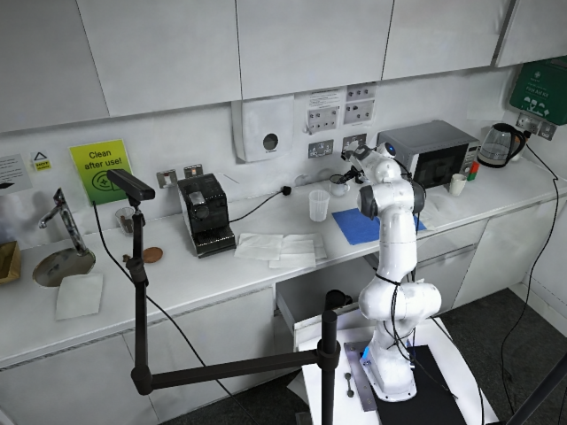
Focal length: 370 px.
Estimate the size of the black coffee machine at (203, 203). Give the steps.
Physical span ≈ 24.8 cm
Edges: (197, 176), (209, 229)
Apparent span = √((209 − 197)² + (229 − 176)²) = 54 px
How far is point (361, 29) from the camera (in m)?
1.383
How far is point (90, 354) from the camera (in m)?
1.381
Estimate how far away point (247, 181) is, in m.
1.915
